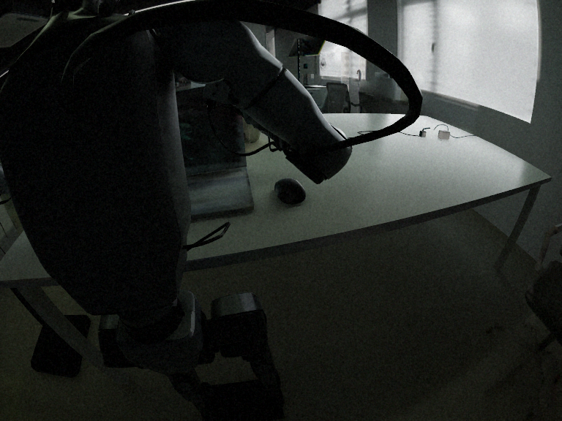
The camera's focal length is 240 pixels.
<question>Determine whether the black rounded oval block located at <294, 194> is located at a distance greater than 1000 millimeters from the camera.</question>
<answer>no</answer>
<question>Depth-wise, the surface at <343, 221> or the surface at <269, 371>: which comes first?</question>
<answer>the surface at <343, 221></answer>
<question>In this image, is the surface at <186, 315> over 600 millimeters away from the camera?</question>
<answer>no</answer>
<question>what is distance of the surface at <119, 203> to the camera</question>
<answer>166 millimeters</answer>
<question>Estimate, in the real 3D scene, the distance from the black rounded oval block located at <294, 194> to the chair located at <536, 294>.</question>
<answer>969 millimeters</answer>
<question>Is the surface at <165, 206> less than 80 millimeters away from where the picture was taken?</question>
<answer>no</answer>
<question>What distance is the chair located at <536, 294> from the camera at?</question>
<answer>494 millimeters</answer>
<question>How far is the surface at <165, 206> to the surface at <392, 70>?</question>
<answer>185 millimeters</answer>
